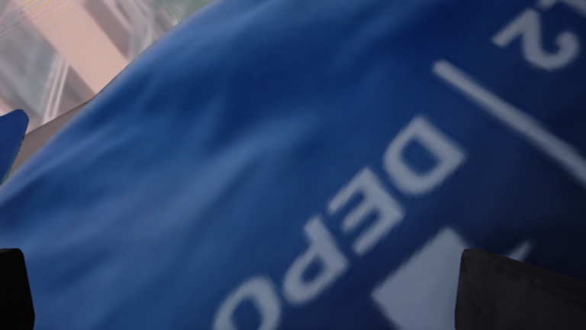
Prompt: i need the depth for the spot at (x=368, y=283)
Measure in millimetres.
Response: 162

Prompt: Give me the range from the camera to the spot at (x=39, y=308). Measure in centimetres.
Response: 22.5

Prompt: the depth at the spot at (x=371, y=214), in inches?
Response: 7.0

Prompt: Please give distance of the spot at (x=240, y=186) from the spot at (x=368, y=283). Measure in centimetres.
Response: 7.7

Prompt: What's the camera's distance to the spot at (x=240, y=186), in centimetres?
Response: 22.4

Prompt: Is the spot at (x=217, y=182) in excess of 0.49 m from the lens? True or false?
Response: False

